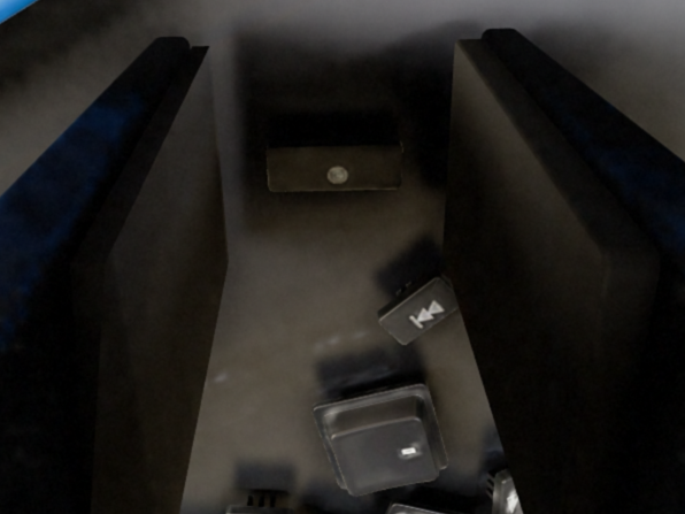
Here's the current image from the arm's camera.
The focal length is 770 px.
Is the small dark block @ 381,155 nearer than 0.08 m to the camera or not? No
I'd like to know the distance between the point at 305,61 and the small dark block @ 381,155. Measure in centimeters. 1.6 cm
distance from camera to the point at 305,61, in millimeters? 99 mm
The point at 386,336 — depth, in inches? 4.7 in
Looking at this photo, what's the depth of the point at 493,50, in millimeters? 82 mm
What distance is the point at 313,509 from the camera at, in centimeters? 13.7 cm
